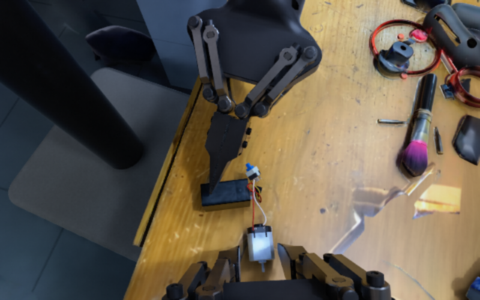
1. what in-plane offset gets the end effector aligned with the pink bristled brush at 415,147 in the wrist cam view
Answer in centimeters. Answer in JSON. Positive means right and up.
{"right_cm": 14.1, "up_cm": 8.1}
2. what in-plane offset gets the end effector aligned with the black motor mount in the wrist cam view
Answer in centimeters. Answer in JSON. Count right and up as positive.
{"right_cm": 14.0, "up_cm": 17.1}
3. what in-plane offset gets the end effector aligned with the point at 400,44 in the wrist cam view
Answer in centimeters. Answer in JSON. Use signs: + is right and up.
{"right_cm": 14.4, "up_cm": 18.5}
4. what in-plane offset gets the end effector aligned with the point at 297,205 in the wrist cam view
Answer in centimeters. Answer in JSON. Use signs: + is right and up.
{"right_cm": 3.5, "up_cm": 3.1}
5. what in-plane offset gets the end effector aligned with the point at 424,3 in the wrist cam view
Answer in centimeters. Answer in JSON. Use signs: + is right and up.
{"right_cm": 19.6, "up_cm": 25.0}
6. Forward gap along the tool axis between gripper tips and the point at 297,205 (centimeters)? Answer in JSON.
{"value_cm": 2.1}
